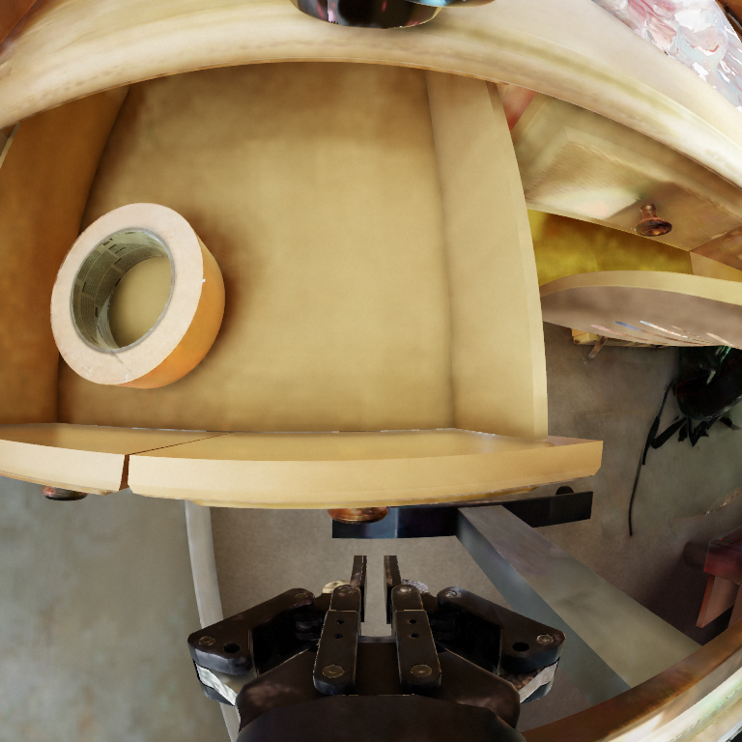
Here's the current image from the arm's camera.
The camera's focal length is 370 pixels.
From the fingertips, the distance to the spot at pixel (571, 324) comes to 0.33 m.
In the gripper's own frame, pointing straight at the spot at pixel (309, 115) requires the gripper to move up.
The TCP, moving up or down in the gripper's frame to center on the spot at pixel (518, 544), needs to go 0.15 m down.
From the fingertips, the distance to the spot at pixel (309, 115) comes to 0.34 m.
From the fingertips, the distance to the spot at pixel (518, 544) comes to 0.43 m.
